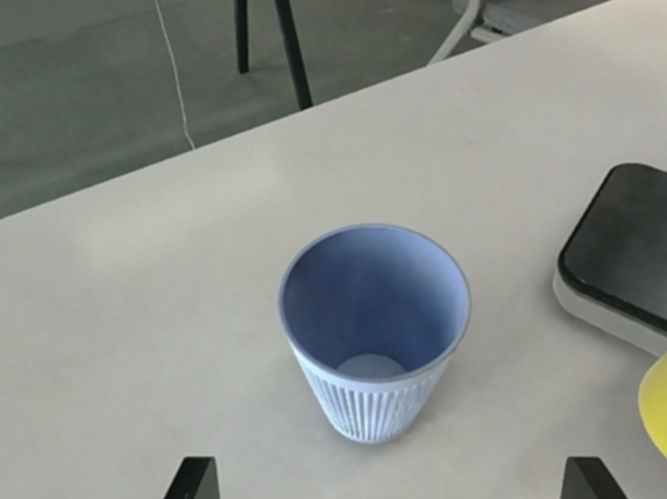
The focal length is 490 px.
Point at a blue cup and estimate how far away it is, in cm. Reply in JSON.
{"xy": [379, 299], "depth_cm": 27.1}
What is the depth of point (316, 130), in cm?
45.7
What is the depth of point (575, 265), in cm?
30.6
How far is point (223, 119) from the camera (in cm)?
172.6
